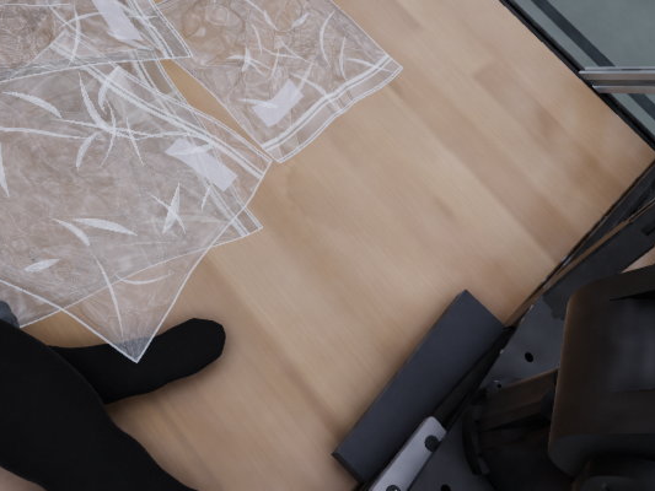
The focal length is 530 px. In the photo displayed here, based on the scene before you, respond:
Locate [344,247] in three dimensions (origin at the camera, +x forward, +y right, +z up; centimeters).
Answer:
(35.4, 1.1, -0.1)

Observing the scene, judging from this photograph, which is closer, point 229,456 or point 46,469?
point 46,469

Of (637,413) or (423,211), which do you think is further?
(423,211)

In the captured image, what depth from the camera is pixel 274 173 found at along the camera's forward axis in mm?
361

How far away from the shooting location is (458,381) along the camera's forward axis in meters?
0.320

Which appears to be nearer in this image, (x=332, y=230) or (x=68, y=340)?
(x=68, y=340)

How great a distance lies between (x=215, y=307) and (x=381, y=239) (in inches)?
4.93

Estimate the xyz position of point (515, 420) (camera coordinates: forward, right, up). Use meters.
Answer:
(0.258, 0.090, -0.084)

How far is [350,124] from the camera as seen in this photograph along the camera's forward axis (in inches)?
15.94

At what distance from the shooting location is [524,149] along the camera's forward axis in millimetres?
459

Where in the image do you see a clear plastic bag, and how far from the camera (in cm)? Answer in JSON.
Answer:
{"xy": [78, 184], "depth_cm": 28.1}

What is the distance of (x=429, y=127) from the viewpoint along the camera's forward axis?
0.432 metres

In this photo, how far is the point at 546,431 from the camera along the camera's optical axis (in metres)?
0.243

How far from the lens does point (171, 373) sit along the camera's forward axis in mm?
269

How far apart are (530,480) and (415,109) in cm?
28.7

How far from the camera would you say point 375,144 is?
0.404m

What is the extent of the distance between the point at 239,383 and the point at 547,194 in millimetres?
299

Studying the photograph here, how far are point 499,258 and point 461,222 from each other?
0.038m
